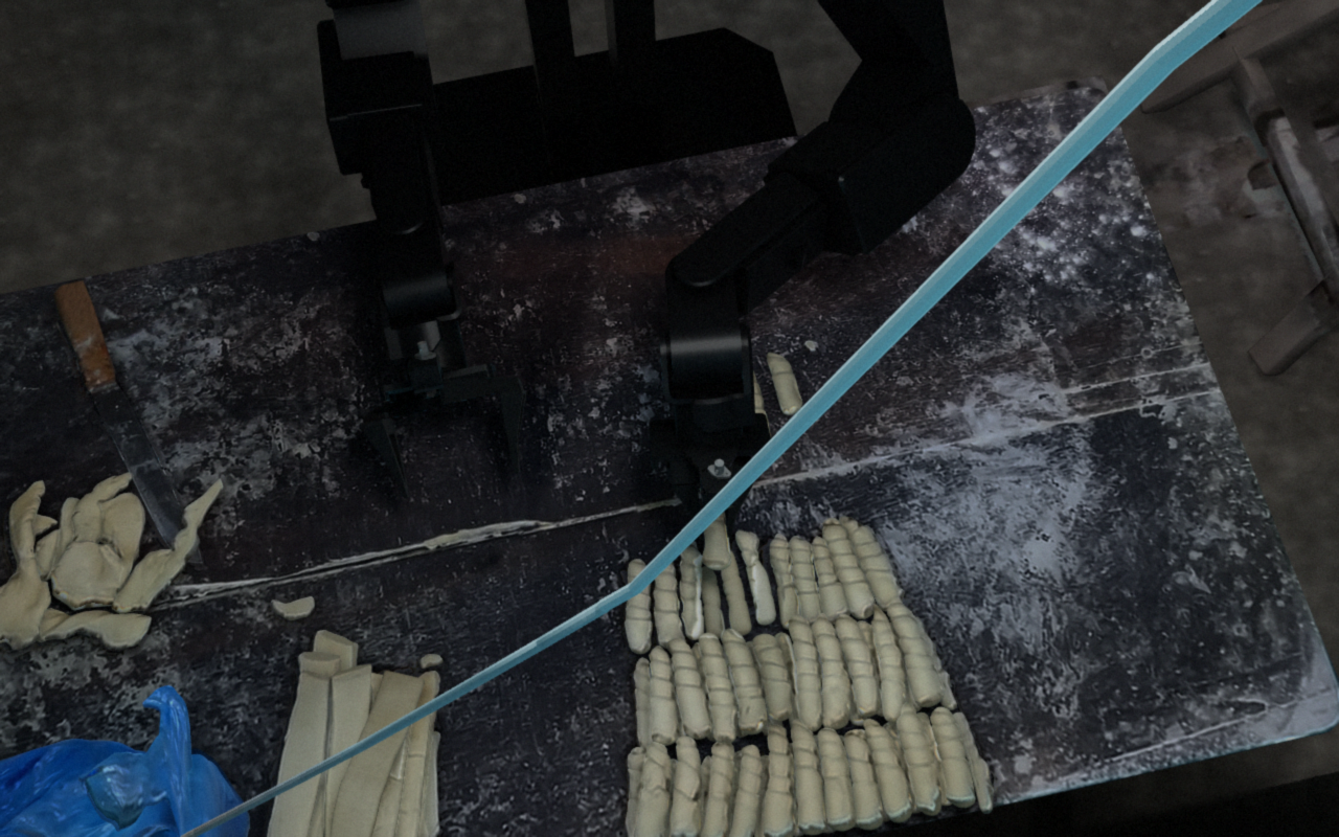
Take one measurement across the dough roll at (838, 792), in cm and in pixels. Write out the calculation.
Actual size ≈ 8.6 cm
Opposite edges: (830, 729), (843, 830)
Size in the image = sqrt((843 - 830)^2 + (830 - 729)^2) = 102 px
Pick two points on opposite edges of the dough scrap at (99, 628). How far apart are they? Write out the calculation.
Actual size ≈ 7.9 cm
Opposite edges: (58, 625), (145, 633)
Size in the image = sqrt((145 - 58)^2 + (633 - 625)^2) = 87 px
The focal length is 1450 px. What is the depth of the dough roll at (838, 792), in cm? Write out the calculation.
Distance from the camera = focal length * actual size / size in the image = 1450 * 8.6 / 102 = 122.3 cm
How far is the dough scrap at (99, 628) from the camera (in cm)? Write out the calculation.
Distance from the camera = focal length * actual size / size in the image = 1450 * 7.9 / 87 = 131.7 cm
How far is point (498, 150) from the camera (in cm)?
215.6
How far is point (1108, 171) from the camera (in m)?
1.501
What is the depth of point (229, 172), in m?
2.443
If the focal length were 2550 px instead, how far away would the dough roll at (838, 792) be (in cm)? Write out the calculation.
Distance from the camera = focal length * actual size / size in the image = 2550 * 8.6 / 102 = 215.0 cm
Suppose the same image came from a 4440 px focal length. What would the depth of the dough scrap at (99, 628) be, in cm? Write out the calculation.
Distance from the camera = focal length * actual size / size in the image = 4440 * 7.9 / 87 = 403.2 cm
